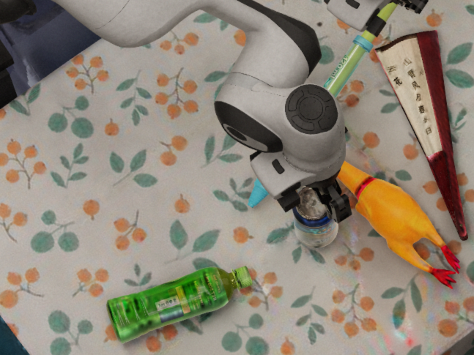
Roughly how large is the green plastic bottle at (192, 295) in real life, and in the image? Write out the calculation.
Real size ~ 19.7 cm
Endpoints: (111, 323), (238, 280)
Size in pixels = sqrt((238 - 111)**2 + (323 - 280)**2) = 134 px
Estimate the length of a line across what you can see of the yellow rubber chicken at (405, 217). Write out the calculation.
Real size ~ 7.0 cm
Endpoints: (383, 237), (419, 206)
Size in pixels = sqrt((419 - 383)**2 + (237 - 206)**2) = 48 px
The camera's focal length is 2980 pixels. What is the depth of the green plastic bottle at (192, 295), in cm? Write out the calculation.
Depth = focal length * real size / size in pixels = 2980 * 19.7 / 134 = 438.1 cm
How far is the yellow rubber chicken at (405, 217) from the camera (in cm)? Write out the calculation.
Depth = focal length * real size / size in pixels = 2980 * 7.0 / 48 = 434.6 cm
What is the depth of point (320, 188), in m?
4.176
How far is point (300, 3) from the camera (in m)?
4.556
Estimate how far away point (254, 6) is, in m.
4.008
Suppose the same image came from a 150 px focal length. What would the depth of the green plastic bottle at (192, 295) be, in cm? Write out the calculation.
Depth = focal length * real size / size in pixels = 150 * 19.7 / 134 = 22.1 cm
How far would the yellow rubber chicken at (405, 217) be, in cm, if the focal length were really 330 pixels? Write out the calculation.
Depth = focal length * real size / size in pixels = 330 * 7.0 / 48 = 48.1 cm
